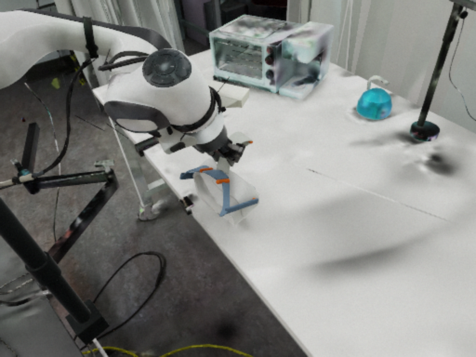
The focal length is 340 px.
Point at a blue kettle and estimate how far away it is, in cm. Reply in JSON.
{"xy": [370, 104], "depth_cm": 115.1}
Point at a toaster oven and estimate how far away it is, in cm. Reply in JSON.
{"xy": [271, 59], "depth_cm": 122.6}
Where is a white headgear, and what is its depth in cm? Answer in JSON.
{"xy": [235, 196], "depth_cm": 76.4}
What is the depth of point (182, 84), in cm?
49.8
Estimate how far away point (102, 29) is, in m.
0.567
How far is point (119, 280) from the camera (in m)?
1.675
